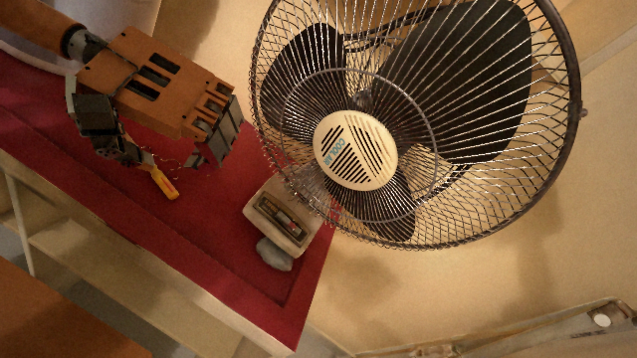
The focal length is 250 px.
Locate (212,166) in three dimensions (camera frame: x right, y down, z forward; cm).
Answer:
(-18.1, -2.1, 41.9)

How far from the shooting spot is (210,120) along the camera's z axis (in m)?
0.35

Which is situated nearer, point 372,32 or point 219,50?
point 372,32

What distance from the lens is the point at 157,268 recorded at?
42.3 cm

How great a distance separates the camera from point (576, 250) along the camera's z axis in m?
0.68

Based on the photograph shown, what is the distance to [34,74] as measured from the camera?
1.545 feet

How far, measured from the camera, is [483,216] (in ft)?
2.32

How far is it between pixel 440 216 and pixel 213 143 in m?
0.67

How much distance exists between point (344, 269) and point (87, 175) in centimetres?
85.6

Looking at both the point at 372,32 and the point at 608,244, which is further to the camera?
the point at 608,244

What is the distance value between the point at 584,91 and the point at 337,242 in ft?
2.50

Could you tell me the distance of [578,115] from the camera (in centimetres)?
23.4

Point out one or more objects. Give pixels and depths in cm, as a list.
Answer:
- grey stone (273, 259): 51.5 cm
- light fitting (545, 334): 77.0 cm
- long yellow handled screwdriver (167, 188): 47.3 cm

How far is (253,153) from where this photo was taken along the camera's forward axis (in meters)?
0.70

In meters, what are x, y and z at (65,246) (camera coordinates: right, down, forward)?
(-0.576, 0.153, 0.560)

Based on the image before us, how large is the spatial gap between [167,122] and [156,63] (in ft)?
0.33

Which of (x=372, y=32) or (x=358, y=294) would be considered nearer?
(x=372, y=32)

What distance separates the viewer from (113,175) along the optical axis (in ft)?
1.47
